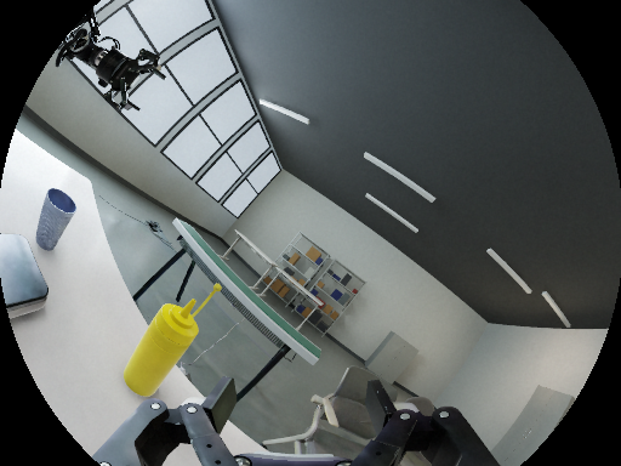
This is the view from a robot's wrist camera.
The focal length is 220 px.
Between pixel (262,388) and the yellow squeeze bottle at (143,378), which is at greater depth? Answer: pixel (262,388)
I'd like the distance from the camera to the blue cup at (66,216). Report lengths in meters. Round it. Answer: 0.21 m
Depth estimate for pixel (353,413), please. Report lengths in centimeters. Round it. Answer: 84 cm
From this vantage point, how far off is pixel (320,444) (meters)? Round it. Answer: 0.66 m
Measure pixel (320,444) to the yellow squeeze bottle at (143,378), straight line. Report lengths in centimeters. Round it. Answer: 95 cm
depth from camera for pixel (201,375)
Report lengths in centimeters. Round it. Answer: 115 cm
